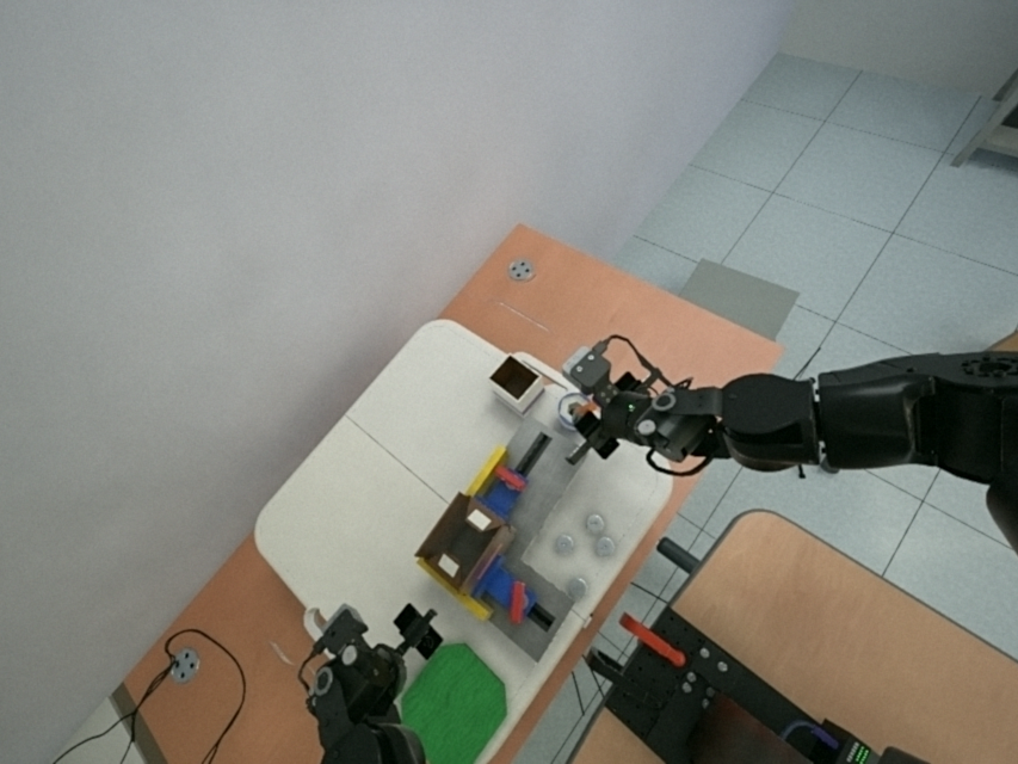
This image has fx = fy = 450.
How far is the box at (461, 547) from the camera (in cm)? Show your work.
True size ≈ 9.9 cm
Endpoints: (440, 576), (490, 510)
Apparent size = √((490 - 440)² + (576 - 510)²) = 83 px
Depth = focal length × true size / apparent size = 450 × 9.9 / 83 = 53.7 cm
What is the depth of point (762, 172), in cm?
195.6
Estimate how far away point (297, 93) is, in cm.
60.4
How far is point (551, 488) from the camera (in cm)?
63.6
